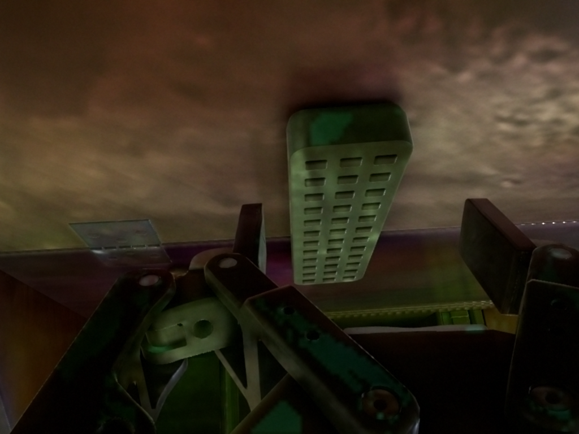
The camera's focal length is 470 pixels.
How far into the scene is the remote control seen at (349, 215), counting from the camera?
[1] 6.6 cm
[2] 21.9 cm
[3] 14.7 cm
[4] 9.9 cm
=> 2
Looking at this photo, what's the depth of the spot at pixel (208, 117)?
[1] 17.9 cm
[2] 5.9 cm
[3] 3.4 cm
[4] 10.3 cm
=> 1
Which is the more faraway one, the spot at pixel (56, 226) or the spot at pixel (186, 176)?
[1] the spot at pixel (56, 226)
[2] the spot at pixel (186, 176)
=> 1
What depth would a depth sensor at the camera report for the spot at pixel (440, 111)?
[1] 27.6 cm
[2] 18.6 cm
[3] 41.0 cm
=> 2
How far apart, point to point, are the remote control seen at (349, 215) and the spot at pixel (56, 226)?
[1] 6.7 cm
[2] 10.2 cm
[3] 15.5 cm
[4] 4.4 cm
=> 3
